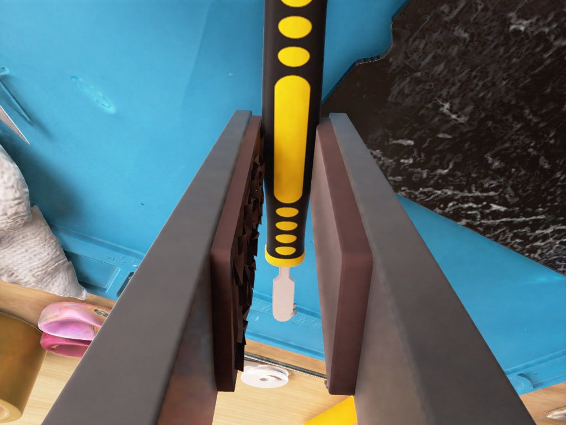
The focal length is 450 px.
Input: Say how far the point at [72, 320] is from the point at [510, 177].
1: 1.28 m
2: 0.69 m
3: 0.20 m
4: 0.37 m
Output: 3
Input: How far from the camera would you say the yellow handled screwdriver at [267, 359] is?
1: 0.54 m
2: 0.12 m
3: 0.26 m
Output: 3
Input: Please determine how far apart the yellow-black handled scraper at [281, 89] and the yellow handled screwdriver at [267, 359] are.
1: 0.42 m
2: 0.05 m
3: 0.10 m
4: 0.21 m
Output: 4
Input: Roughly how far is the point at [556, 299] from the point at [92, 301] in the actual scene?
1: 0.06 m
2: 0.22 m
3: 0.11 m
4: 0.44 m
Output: 2
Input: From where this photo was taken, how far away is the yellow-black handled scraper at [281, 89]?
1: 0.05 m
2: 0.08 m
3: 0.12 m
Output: 2
